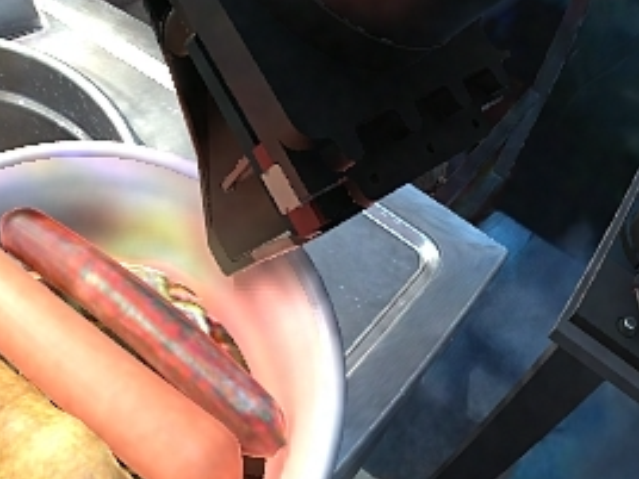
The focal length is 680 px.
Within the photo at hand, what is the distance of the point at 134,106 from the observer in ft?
1.695

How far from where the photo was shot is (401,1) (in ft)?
0.376

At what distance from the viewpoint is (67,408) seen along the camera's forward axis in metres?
0.175

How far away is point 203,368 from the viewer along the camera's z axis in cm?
18.4

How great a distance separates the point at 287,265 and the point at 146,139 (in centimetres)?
33.0

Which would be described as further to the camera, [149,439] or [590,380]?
[590,380]

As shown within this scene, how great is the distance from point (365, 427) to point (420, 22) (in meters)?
0.290

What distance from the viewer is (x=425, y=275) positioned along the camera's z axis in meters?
0.451

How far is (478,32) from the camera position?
165mm

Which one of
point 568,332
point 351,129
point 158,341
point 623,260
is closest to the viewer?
point 351,129

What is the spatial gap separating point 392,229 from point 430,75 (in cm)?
33.0

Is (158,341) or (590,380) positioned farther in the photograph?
(590,380)

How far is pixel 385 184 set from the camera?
13.7 cm

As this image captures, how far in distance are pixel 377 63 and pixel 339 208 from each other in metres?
0.031

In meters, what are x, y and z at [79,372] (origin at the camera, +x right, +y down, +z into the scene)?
(-0.064, 0.036, 0.173)

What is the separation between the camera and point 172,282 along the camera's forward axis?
0.235 metres

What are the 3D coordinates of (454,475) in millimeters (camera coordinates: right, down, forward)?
(167, 286, 784)
